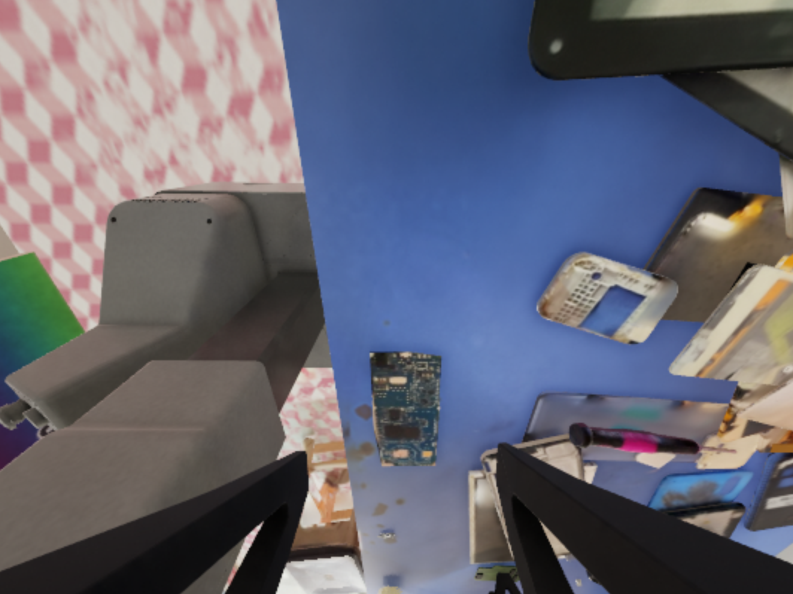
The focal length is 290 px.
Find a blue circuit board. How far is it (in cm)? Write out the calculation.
Pixel: (416, 444)
Endpoints: (373, 408), (439, 408)
Size in the image = 439 - 373 = 66 px
Real size ≈ 4.9 cm
Distance from the camera = focal length × real size / size in the image = 290 × 4.9 / 66 = 21.5 cm
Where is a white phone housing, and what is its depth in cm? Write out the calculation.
Pixel: (644, 294)
Endpoints: (551, 280), (662, 315)
Size in the image = √((662 - 551)² + (315 - 280)²) = 116 px
Real size ≈ 7.0 cm
Distance from the camera = focal length × real size / size in the image = 290 × 7.0 / 116 = 17.5 cm
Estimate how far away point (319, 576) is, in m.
1.138
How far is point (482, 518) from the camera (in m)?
0.293
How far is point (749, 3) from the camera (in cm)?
8.9
